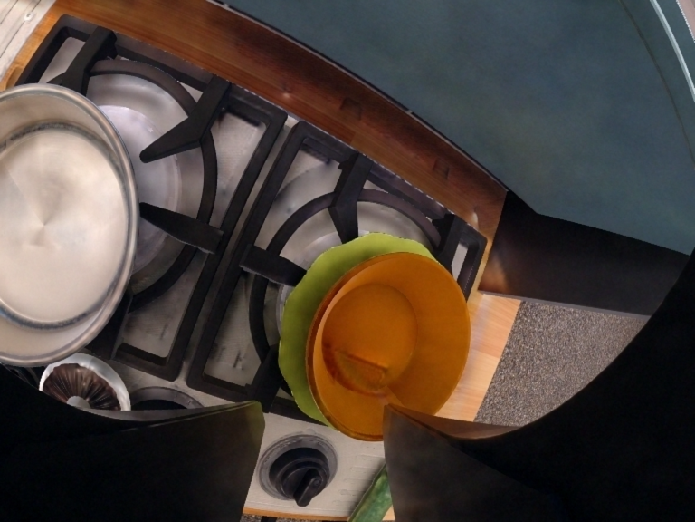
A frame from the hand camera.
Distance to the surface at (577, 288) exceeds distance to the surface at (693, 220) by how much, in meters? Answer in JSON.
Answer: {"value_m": 0.083}
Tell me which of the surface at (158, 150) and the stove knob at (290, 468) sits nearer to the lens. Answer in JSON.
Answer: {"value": "surface at (158, 150)"}
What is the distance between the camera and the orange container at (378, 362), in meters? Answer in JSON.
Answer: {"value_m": 0.160}
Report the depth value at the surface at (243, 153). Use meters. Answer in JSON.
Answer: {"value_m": 0.154}
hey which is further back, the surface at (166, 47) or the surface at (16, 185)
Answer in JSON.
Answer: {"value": "surface at (166, 47)"}
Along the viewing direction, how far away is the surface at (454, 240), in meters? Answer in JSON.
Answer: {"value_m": 0.185}
